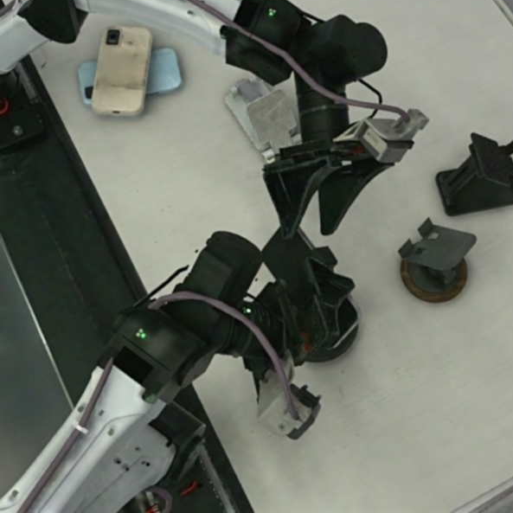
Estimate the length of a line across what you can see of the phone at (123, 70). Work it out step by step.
Real span ≈ 7.7 cm
Endpoints: (97, 67), (147, 73)
Apparent span = √((147 − 97)² + (73 − 67)²) = 50 px
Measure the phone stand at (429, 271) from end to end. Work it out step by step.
Real span ≈ 11.0 cm
Endpoints: (420, 299), (446, 227)
Apparent span = √((446 − 420)² + (299 − 227)²) = 77 px
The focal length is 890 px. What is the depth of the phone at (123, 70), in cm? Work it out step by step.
Depth = focal length × real span ÷ apparent span = 890 × 7.7 ÷ 50 = 137.1 cm
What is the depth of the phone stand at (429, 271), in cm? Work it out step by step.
Depth = focal length × real span ÷ apparent span = 890 × 11.0 ÷ 77 = 127.1 cm
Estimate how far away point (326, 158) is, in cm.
93.0
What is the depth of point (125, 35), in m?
1.36
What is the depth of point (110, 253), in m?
1.26
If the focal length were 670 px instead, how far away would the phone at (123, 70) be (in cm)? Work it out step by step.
Depth = focal length × real span ÷ apparent span = 670 × 7.7 ÷ 50 = 103.2 cm
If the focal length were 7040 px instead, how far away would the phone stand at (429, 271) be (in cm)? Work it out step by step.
Depth = focal length × real span ÷ apparent span = 7040 × 11.0 ÷ 77 = 1005.7 cm
